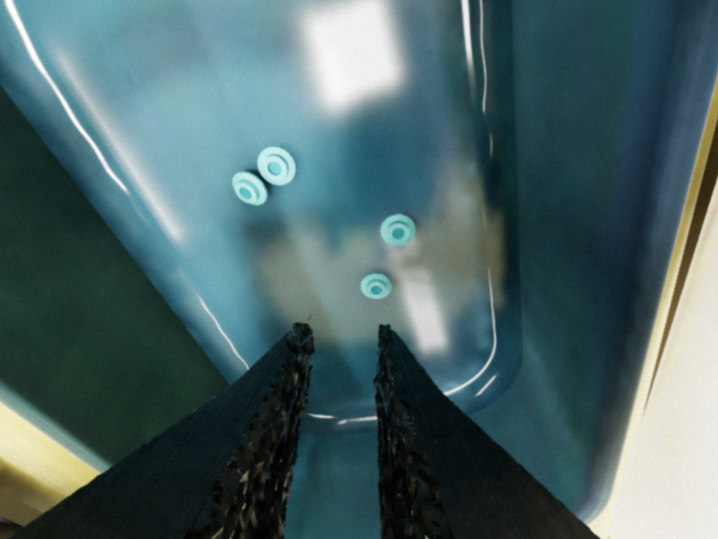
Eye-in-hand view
The surface at column 63, row 195 from the light turquoise round disc near column 381, row 285, distance?
=> 100 mm
Determine the distance from the surface at column 164, row 385 to the surface at column 217, row 202.
=> 66 mm
Does the surface at column 527, row 402 fall at a range of less than 90 mm from the camera?
=> no
Please report the distance between the lens and the surface at column 217, row 202.
=> 109 mm
